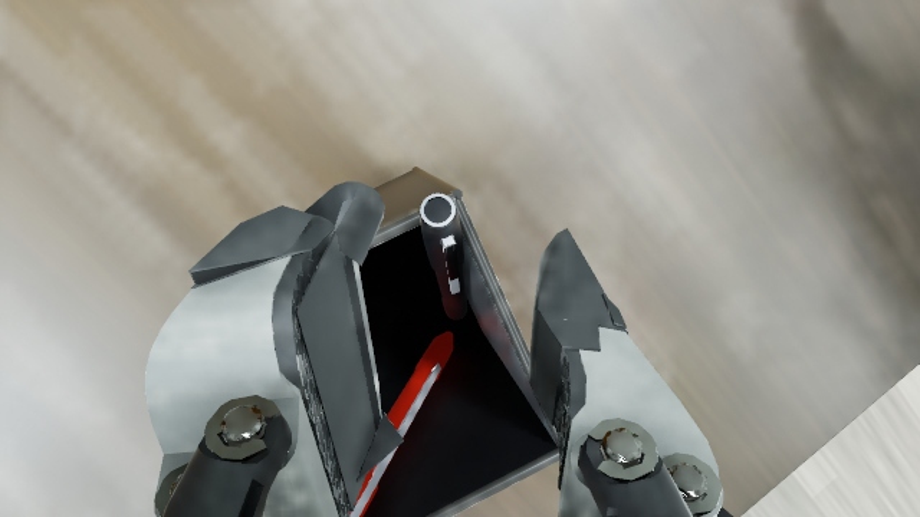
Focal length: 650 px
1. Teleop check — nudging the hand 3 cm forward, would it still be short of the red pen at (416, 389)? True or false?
True.
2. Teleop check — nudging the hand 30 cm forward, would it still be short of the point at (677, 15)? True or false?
False.
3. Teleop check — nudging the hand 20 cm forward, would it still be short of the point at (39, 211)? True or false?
False.
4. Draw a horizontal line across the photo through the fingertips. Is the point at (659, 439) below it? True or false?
True.
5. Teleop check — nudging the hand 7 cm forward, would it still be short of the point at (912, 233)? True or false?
True.
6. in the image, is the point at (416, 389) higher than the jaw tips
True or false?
False.
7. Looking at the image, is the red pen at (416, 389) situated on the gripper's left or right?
Left.
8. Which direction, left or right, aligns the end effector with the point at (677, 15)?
Right.
